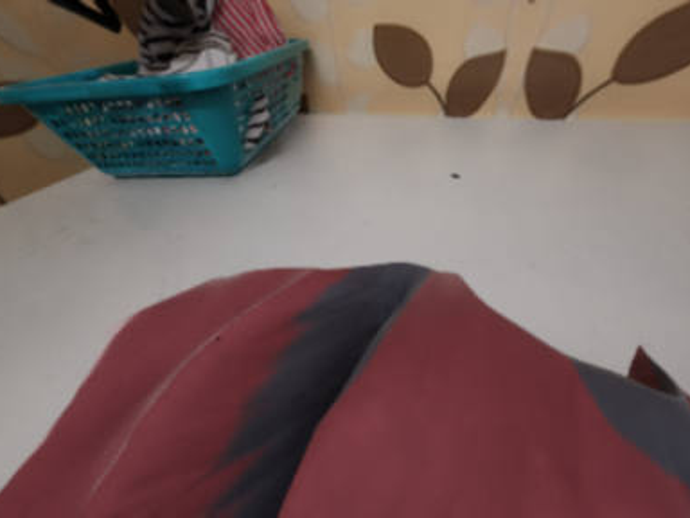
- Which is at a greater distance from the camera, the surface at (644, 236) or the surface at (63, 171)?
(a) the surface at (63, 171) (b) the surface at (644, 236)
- a
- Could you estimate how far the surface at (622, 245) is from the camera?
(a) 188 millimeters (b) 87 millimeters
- a
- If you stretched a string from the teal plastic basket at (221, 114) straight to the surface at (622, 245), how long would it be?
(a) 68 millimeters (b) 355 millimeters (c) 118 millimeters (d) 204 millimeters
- b
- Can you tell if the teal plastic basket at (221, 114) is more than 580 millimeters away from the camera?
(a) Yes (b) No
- b
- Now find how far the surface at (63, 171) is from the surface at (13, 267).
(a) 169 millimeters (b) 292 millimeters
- b
